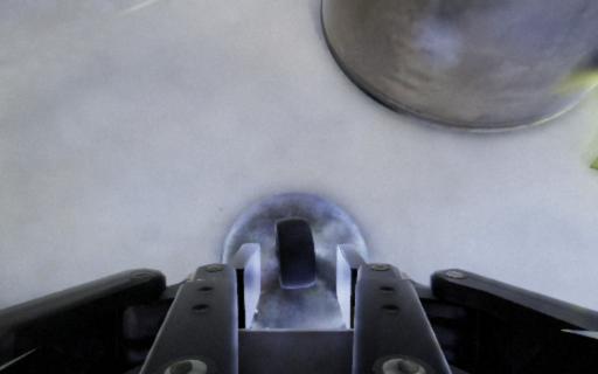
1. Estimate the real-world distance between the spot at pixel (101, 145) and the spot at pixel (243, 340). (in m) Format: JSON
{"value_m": 0.189}
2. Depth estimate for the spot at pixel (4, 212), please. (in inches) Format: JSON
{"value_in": 7.6}
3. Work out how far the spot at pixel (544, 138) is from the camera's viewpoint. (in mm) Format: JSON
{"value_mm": 206}
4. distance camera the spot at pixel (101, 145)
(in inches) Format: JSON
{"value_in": 8.1}
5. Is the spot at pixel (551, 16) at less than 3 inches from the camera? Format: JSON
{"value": false}
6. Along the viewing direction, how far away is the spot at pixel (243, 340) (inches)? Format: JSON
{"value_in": 2.4}
